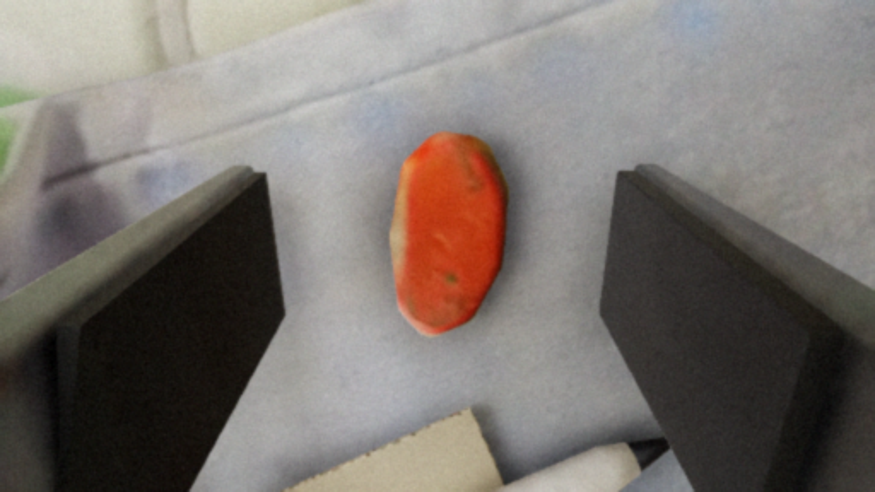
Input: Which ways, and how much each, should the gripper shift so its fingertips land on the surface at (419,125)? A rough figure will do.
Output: Left by 0 cm, up by 2 cm, forward by 2 cm.
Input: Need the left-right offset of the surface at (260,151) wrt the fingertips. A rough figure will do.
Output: Left by 4 cm.
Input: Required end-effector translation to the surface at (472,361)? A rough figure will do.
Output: Right by 1 cm, down by 3 cm, forward by 1 cm.
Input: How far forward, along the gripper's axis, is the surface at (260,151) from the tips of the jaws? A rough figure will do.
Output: Around 2 cm.
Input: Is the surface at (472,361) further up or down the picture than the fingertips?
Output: Down.
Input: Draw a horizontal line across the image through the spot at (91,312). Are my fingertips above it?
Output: Yes.
